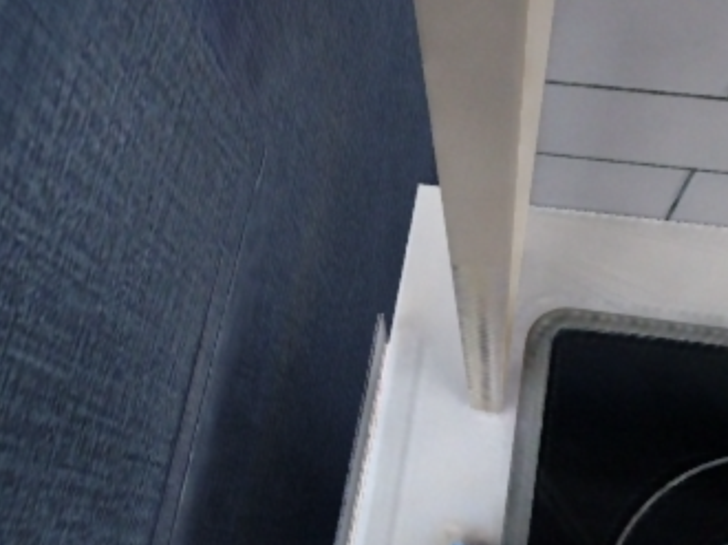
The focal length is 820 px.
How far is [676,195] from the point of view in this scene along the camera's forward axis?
0.254 metres

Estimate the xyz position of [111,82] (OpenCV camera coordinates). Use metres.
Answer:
(-0.073, -0.055, 0.248)

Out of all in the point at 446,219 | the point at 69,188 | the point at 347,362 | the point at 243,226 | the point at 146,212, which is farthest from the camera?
the point at 347,362

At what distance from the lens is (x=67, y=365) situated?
239 millimetres

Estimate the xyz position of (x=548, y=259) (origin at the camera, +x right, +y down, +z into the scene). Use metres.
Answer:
(0.062, -0.004, 0.272)

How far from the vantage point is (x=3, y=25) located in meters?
0.198

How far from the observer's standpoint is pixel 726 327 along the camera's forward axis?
25.3cm

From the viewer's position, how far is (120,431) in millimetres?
275

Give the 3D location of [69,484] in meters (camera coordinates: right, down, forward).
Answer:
(-0.087, 0.063, 0.247)

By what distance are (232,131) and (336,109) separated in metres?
0.176

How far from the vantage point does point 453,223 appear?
0.125 metres

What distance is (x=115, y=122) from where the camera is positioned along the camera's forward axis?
252mm

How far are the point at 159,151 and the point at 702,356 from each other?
0.620ft

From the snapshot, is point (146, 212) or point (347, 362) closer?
point (146, 212)

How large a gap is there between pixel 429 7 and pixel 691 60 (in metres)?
0.136

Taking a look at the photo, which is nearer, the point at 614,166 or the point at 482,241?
the point at 482,241

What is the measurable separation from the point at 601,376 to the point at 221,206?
17.1 cm

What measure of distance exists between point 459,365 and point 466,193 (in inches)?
6.11

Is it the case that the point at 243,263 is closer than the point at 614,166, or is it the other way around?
the point at 614,166

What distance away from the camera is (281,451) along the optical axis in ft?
1.559

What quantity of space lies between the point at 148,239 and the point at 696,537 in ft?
0.647

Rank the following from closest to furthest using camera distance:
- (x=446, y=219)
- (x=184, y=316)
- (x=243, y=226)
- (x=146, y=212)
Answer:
(x=446, y=219) < (x=146, y=212) < (x=184, y=316) < (x=243, y=226)

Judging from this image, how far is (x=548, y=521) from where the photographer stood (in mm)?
238
